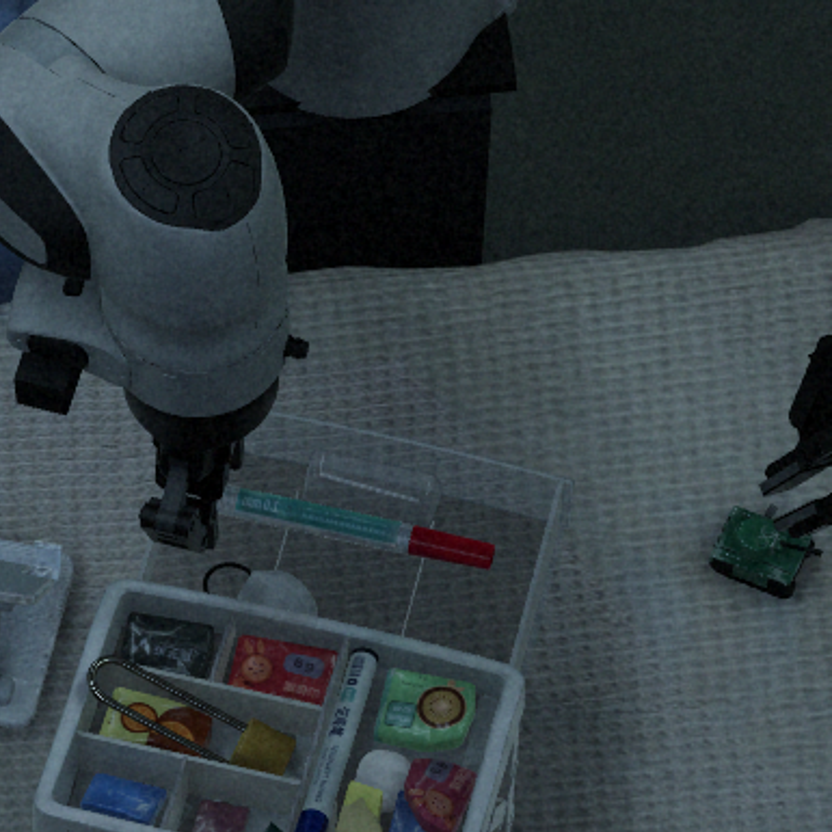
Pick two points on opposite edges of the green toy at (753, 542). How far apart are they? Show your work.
Real size: about 4.7 cm
Endpoints: (723, 527), (801, 566)
Size in the image = sqrt((801 - 723)^2 + (566 - 527)^2) = 87 px
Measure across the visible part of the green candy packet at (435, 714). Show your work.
Real size: about 3.9 cm
Endpoints: (426, 751), (445, 678)
Size in the image = sqrt((445 - 426)^2 + (751 - 678)^2) = 75 px
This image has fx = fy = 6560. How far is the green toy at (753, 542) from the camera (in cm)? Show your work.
Depth = focal length * real size / size in the image = 6560 * 4.7 / 87 = 354.4 cm
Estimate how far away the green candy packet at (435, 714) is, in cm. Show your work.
Depth = focal length * real size / size in the image = 6560 * 3.9 / 75 = 341.1 cm
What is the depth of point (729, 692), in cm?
348.5
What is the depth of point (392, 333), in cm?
360.2
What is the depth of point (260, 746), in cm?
324.5
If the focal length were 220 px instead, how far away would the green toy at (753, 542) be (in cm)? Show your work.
Depth = focal length * real size / size in the image = 220 * 4.7 / 87 = 11.9 cm
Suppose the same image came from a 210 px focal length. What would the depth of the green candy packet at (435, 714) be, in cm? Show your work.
Depth = focal length * real size / size in the image = 210 * 3.9 / 75 = 10.9 cm
